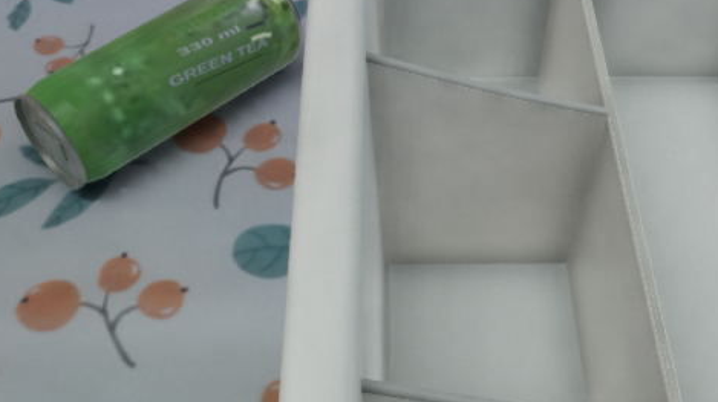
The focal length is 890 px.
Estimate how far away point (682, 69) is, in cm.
21.0
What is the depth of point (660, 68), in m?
0.210
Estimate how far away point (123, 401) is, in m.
0.388
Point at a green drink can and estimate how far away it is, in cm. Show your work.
Pixel: (78, 118)
Edges: (35, 148), (295, 6)
Apparent span = √((295 − 35)² + (148 − 6)²) = 296 px
Physical span ≈ 15.4 cm
Distance = focal length × physical span ÷ apparent span = 890 × 15.4 ÷ 296 = 46.3 cm
